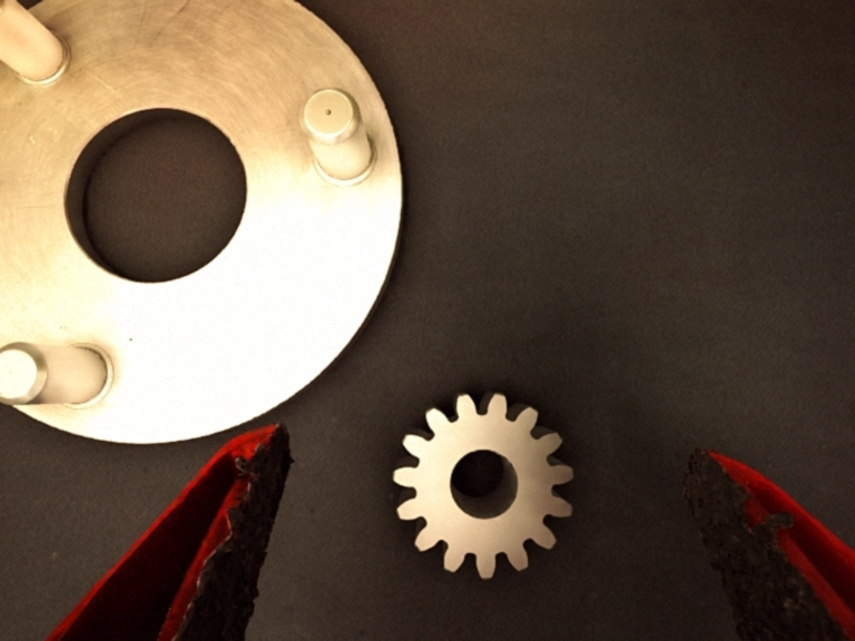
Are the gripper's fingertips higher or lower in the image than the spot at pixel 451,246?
lower
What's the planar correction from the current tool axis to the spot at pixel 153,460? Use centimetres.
8.9 centimetres left and 3.2 centimetres down
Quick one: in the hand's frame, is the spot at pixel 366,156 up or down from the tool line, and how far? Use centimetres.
4.5 centimetres up
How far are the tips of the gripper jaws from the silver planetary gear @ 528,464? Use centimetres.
3.2 centimetres
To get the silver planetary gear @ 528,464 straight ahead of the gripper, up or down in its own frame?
down
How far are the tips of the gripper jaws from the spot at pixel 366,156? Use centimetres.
9.1 centimetres
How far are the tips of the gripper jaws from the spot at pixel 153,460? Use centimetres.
10.4 centimetres
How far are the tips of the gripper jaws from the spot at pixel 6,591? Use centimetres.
14.3 centimetres
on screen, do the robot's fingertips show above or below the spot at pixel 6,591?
above
